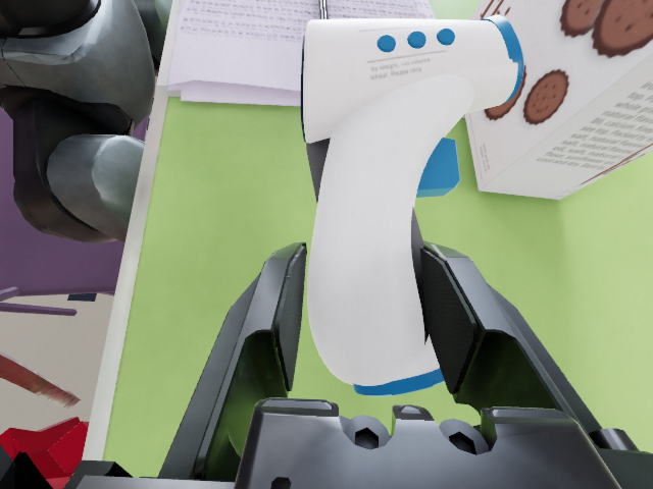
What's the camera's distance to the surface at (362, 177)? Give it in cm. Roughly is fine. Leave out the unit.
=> 9
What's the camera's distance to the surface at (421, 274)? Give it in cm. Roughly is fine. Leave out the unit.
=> 9
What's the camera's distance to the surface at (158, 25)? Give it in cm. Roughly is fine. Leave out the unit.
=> 30
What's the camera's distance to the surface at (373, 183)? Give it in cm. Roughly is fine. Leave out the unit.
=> 9
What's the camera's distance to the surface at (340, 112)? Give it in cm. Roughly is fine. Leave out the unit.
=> 10
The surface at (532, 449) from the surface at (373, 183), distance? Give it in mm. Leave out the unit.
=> 79
